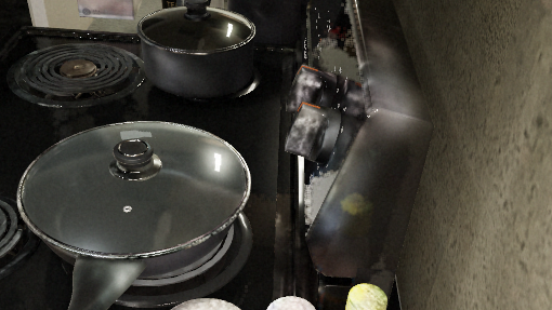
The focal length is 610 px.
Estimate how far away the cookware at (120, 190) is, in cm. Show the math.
Actual size ~ 26.2 cm
Edges: (17, 190), (249, 190)
Size in the image = 249 - 17 = 232 px
Depth = focal length * actual size / size in the image = 610 * 26.2 / 232 = 68.9 cm
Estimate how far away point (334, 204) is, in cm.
51.7
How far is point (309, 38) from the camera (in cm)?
81.7
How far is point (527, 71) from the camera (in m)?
0.434
